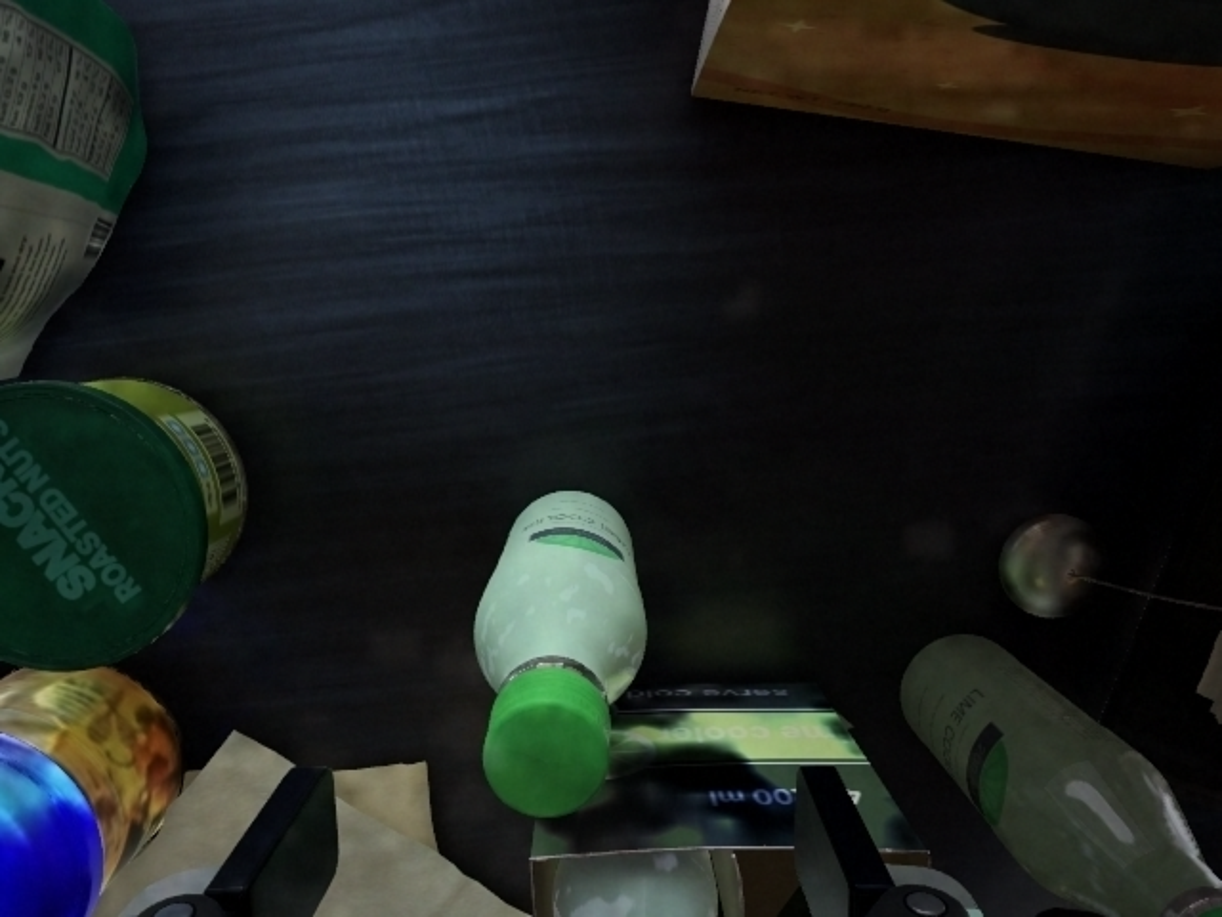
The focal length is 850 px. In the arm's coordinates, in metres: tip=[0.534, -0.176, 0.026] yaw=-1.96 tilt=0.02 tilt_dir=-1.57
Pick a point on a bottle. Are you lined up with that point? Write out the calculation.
Bottle: pixel (1014, 723)
Where the gripper would land: (573, 731)
Gap right in the picture ≈ 0.137 m
Gap up in the picture ≈ -0.031 m
Picture right, in the arm's axes = (cos(yaw), sin(yaw)) = (cos(-1.96), sin(-1.96)) = (-0.379, -0.925)
Picture up, in the arm's axes = (-sin(yaw), cos(yaw)) = (0.925, -0.379)
Move = gap right × picture right + gap up × picture up = 0.137 × (-0.379, -0.925) + (-0.031) × (0.925, -0.379) = (-0.081, -0.115) m
New position = tip + move = (0.534, -0.176) + (-0.081, -0.115) = (0.453, -0.291) m
Distance to move = √((-0.081)² + (-0.115)²) = 0.141 m
Lined up (within 0.02 m)? 0.141 ≥ 0.02, so no
